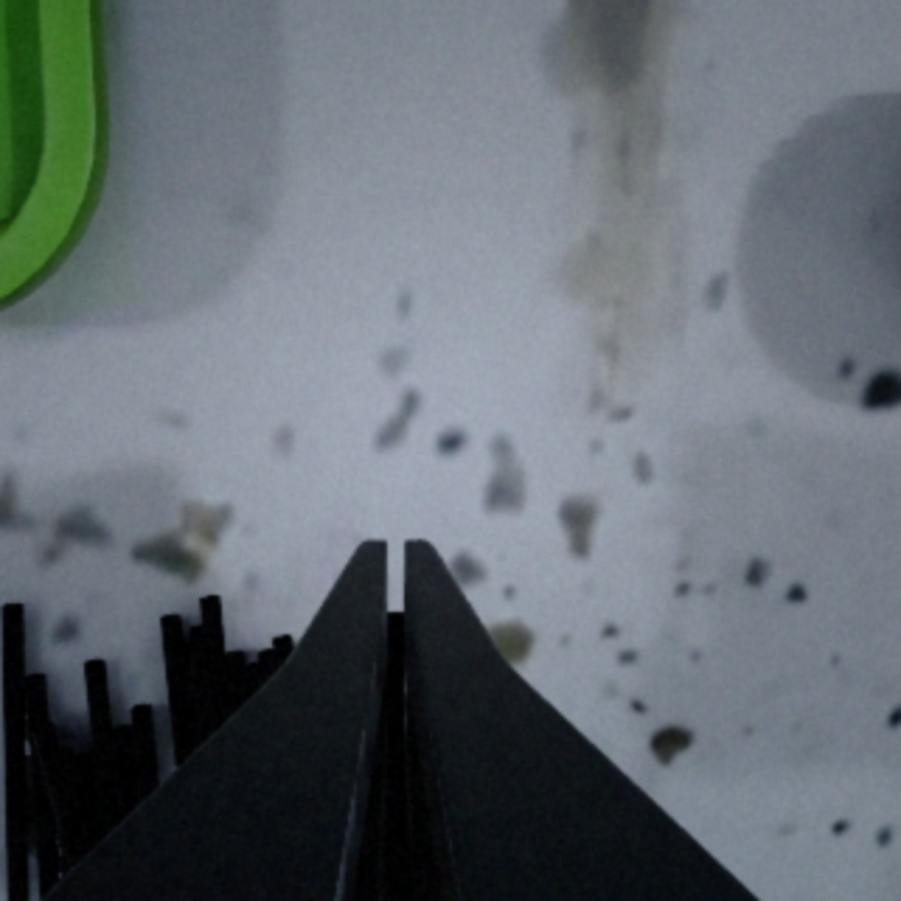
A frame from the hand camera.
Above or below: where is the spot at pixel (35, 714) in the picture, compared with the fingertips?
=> below
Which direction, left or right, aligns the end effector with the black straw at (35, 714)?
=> left
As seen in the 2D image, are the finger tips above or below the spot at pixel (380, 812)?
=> above
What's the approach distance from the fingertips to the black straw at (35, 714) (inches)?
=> 2.4 inches
